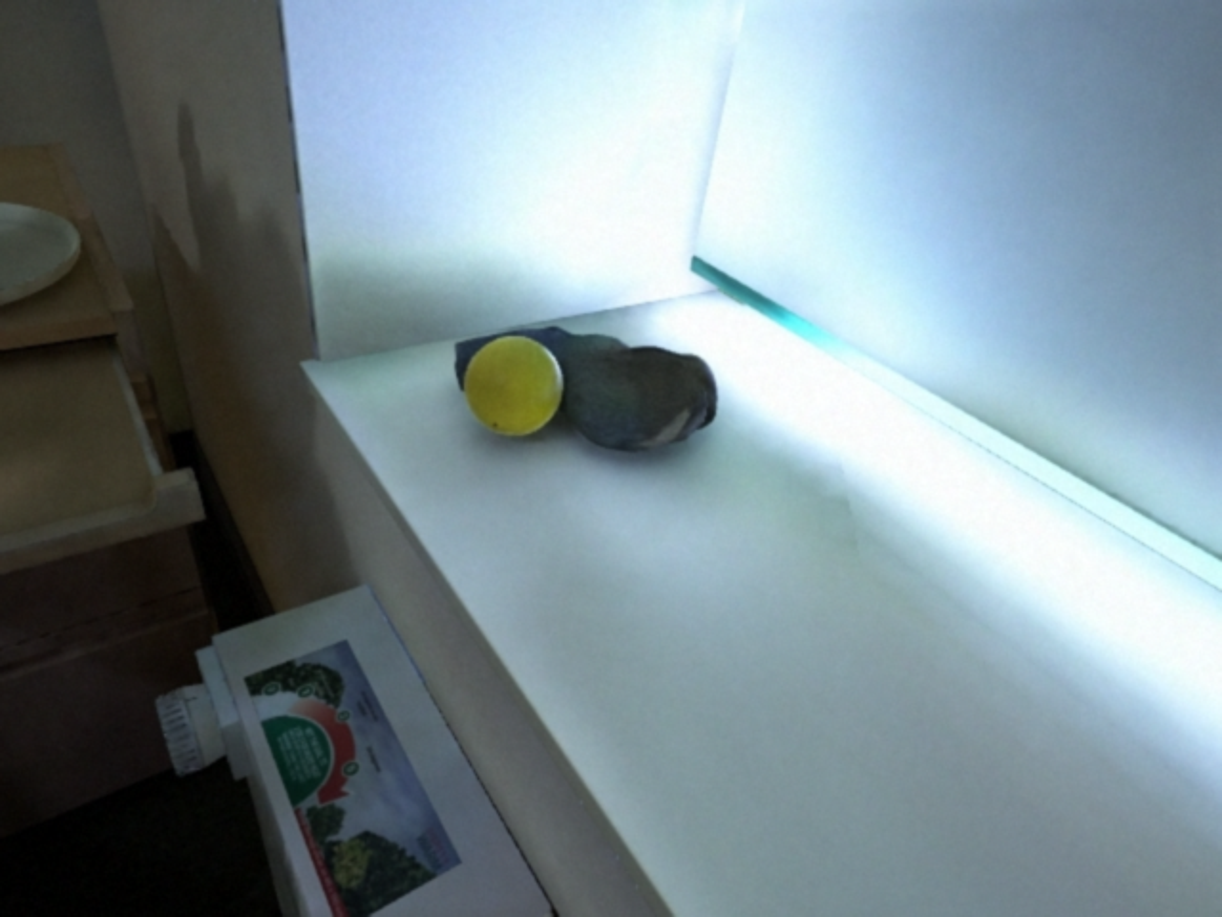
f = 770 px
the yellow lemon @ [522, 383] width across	6.6 centimetres
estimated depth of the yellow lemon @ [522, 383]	51.3 centimetres
